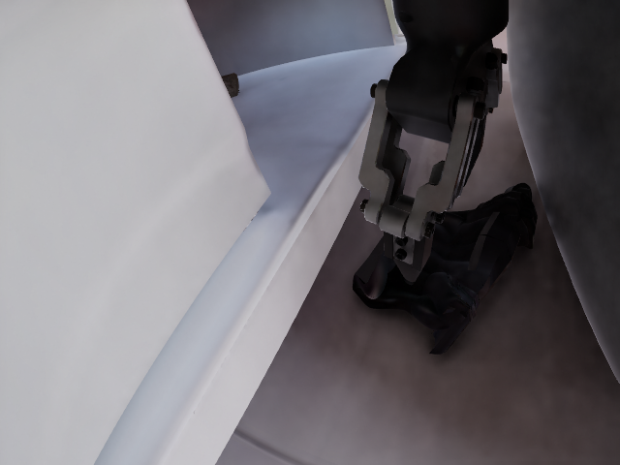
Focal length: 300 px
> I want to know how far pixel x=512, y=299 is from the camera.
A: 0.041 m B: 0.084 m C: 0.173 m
C
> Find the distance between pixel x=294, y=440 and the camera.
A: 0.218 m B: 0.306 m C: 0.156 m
C
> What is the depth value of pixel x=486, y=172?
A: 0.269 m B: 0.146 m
A
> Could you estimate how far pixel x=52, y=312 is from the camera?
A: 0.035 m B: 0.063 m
B
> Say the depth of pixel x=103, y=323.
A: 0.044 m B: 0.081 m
B
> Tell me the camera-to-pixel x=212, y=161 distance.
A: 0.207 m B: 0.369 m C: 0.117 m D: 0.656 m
C
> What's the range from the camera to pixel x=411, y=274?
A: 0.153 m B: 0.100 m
A
